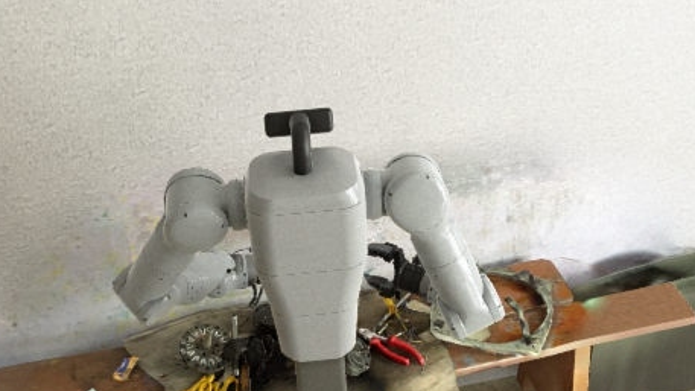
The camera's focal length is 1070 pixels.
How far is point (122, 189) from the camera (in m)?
2.525
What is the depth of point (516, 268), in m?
2.859
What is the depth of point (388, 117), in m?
2.554
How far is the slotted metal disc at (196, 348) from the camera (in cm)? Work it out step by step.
True size ≈ 10.3 cm
Edges: (179, 348), (222, 348)
Size in pixels = 222 − 179 = 43 px
Depth = focal length × true size / size in pixels = 1070 × 10.3 / 43 = 256.3 cm
